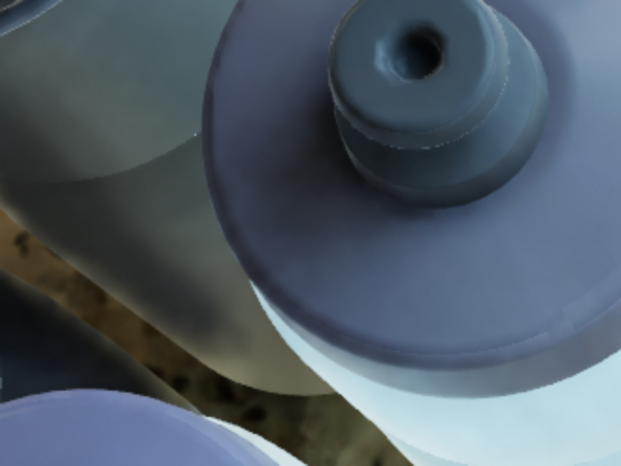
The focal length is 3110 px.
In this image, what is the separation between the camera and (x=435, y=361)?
0.37 metres

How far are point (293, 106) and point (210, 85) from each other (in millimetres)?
13

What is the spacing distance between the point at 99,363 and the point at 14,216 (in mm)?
31

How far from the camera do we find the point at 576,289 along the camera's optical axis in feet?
1.21

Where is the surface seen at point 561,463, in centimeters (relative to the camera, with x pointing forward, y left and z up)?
(41.6, -3.4, -3.1)

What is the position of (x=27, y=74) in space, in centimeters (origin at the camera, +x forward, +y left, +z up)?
(40.7, 3.7, 2.1)

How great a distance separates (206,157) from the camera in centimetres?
38.6

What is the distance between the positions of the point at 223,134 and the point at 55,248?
119 mm

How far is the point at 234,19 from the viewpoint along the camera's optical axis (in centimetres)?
38.8

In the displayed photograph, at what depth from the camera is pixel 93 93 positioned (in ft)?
1.38

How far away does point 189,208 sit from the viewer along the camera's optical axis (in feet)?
1.55

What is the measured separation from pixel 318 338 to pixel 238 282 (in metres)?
0.13

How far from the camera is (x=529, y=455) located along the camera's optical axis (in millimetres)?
410

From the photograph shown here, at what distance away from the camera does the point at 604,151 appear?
14.55 inches

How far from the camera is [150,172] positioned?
0.46 metres

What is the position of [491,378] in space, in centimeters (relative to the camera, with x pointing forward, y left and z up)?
(37.6, -2.2, -1.8)

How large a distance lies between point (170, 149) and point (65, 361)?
0.06 m
